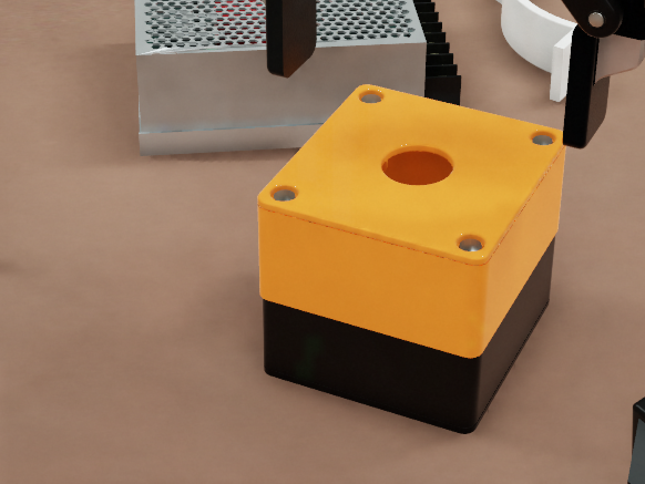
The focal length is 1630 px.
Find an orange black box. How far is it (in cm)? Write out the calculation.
Pixel: (366, 212)
Opposite edges: (366, 405), (438, 100)
Span in pixels = sqrt((438 - 366)^2 + (405 - 100)^2) = 313 px
Real span: about 9.9 cm
Distance from the camera = focal length * real span / span in pixels = 1630 * 9.9 / 313 = 51.6 cm
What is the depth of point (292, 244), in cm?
47.9
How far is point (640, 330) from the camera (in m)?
0.54
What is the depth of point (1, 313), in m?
0.53
